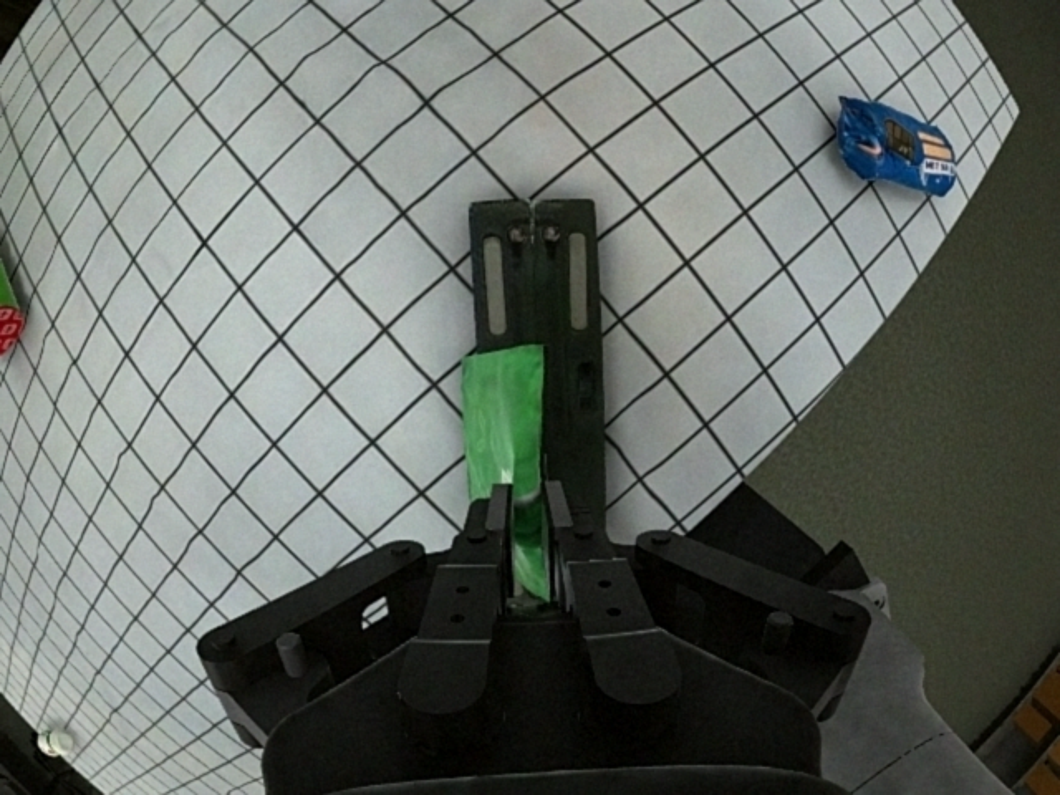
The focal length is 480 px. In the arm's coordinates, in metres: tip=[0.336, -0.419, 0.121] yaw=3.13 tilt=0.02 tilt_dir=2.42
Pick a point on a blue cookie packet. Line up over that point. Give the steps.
Blue cookie packet: pixel (867, 126)
Where the gripper would land: (521, 443)
Error right in the image ≈ 0.192 m
Error up in the image ≈ 0.171 m
Image right, in the arm's axes = (cos(yaw), sin(yaw)) = (cos(3.13), sin(3.13)) = (-1.000, 0.012)
Image up, in the arm's axes = (-sin(yaw), cos(yaw)) = (-0.012, -1.000)
Move = error right × image right + error up × image up = 0.192 × (-1.000, 0.012) + 0.171 × (-0.012, -1.000) = (-0.194, -0.169) m
Target = tip + move = (0.336, -0.419) + (-0.194, -0.169) = (0.142, -0.588) m
Distance to move = √((-0.194)² + (-0.169)²) = 0.257 m
Lined up already (within 0.02 m)? 0.257 ≥ 0.02, so no
